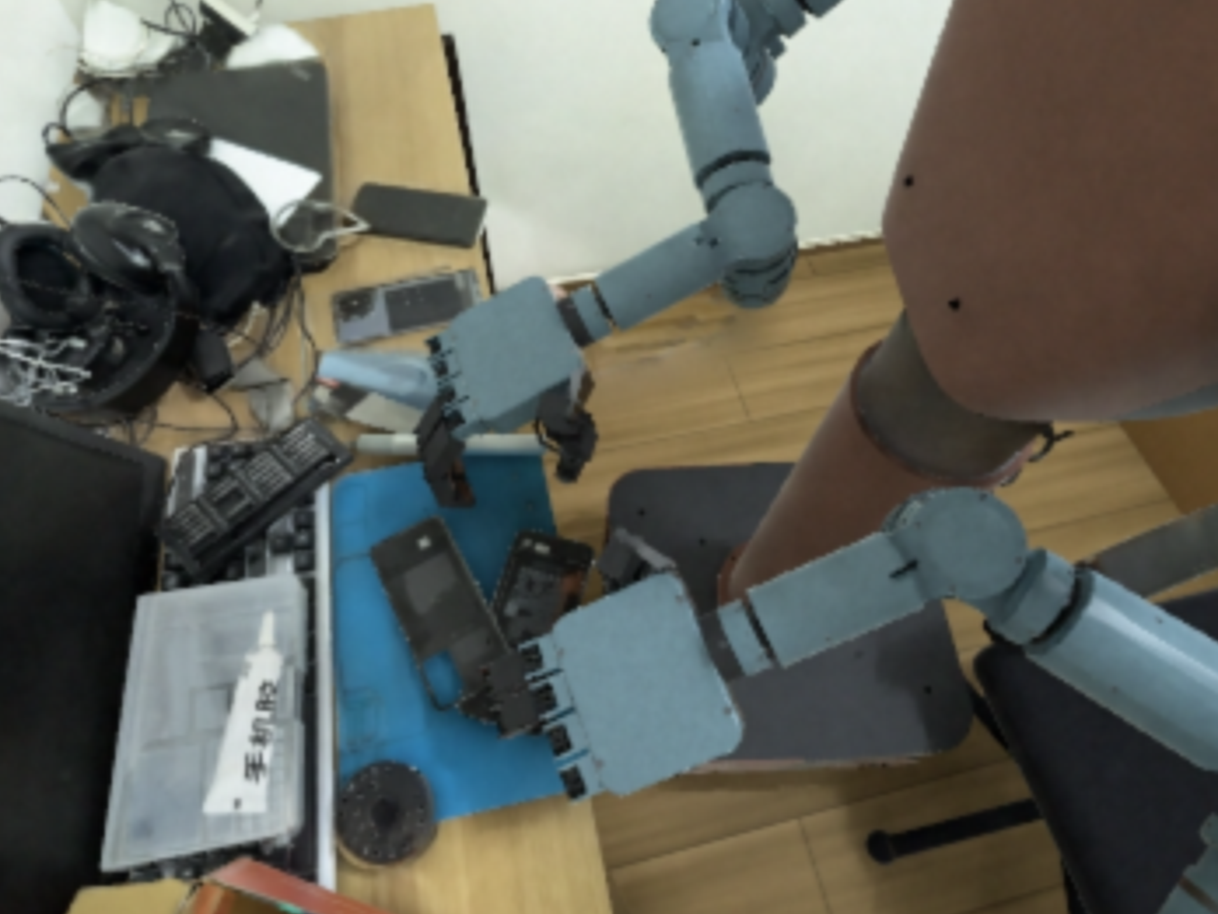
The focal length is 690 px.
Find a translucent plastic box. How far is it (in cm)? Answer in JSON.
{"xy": [173, 635], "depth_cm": 52.0}
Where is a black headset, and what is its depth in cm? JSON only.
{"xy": [138, 236], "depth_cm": 66.6}
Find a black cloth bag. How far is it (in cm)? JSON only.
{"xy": [215, 190], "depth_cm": 75.6}
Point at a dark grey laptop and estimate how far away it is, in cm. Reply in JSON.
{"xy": [299, 134], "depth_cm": 83.7}
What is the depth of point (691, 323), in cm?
170.7
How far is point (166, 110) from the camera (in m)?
0.85
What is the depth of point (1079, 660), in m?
0.39
